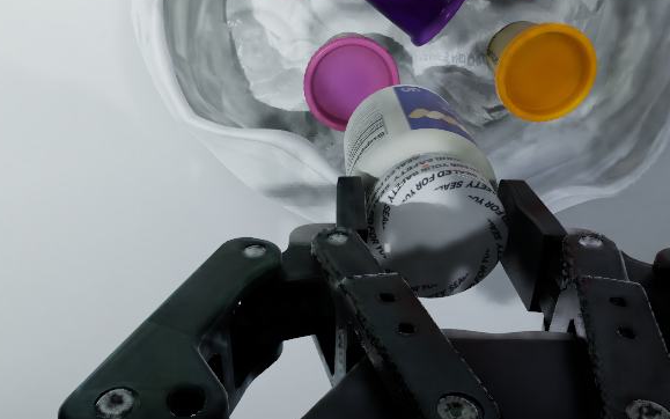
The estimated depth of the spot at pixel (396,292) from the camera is ten centimetres.
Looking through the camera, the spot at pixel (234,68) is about thirty-six centimetres away.
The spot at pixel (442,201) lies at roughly fifteen centimetres from the camera.
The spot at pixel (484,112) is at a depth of thirty-seven centimetres.
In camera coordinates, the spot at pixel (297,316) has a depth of thirteen centimetres.
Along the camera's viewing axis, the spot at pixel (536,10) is thirty-four centimetres out.
